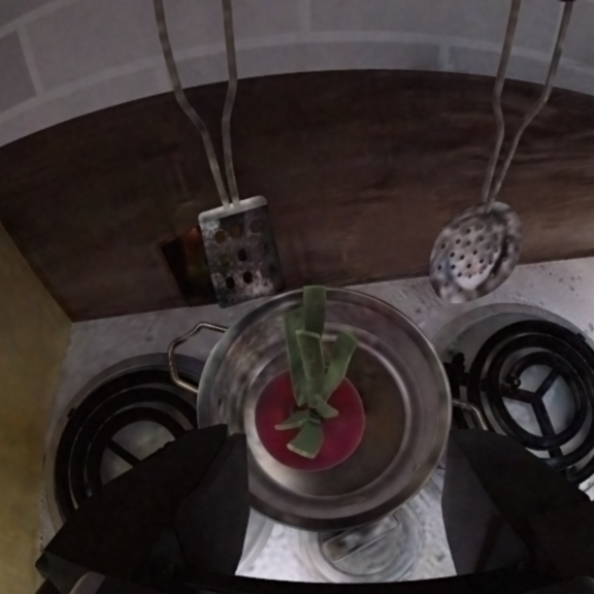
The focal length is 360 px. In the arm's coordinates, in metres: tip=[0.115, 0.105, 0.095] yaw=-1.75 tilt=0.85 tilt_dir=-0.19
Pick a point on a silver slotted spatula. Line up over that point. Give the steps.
Silver slotted spatula: at (225, 215)
Spot straight below the gripper: (344, 503)
Error right in the image ≈ -0.044 m
Error up in the image ≈ 0.080 m
Image right, in the arm's axes = (cos(yaw), sin(yaw)) = (cos(-1.75), sin(-1.75)) = (-0.178, -0.984)
Image up, in the arm's axes = (-sin(yaw), cos(yaw)) = (0.984, -0.178)
Move = error right * image right + error up * image up = -0.044 * (-0.178, -0.984) + 0.080 * (0.984, -0.178) = (0.087, 0.029) m
New position = tip + move = (0.115, 0.105) + (0.087, 0.029) = (0.202, 0.134) m
Length of the move = sqrt(0.087^2 + 0.029^2) = 0.092 m
Lined up already (within 0.02 m)? 0.092 >= 0.02, so no
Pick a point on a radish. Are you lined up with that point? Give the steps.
Radish: at (304, 433)
Spot straight below the gripper: (344, 503)
Error right in the image ≈ -0.011 m
Error up in the image ≈ 0.011 m
Image right, in the arm's axes = (cos(yaw), sin(yaw)) = (cos(-1.75), sin(-1.75)) = (-0.178, -0.984)
Image up, in the arm's axes = (-sin(yaw), cos(yaw)) = (0.984, -0.178)
Move = error right * image right + error up * image up = -0.011 * (-0.178, -0.984) + 0.011 * (0.984, -0.178) = (0.013, 0.009) m
New position = tip + move = (0.115, 0.105) + (0.013, 0.009) = (0.128, 0.114) m
Length of the move = sqrt(0.013^2 + 0.009^2) = 0.016 m
Lined up (within 0.02 m)? 0.016 < 0.02, so yes
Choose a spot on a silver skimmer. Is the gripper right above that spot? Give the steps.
Silver skimmer: at (500, 216)
Spot straight below the gripper: (344, 503)
Error right in the image ≈ 0.061 m
Error up in the image ≈ 0.091 m
Image right, in the arm's axes = (cos(yaw), sin(yaw)) = (cos(-1.75), sin(-1.75)) = (-0.178, -0.984)
Image up, in the arm's axes = (-sin(yaw), cos(yaw)) = (0.984, -0.178)
Move = error right * image right + error up * image up = 0.061 * (-0.178, -0.984) + 0.091 * (0.984, -0.178) = (0.079, -0.076) m
New position = tip + move = (0.115, 0.105) + (0.079, -0.076) = (0.194, 0.029) m
Length of the move = sqrt(0.079^2 + (-0.076)^2) = 0.110 m
Lined up (within 0.02 m)? 0.110 >= 0.02, so no
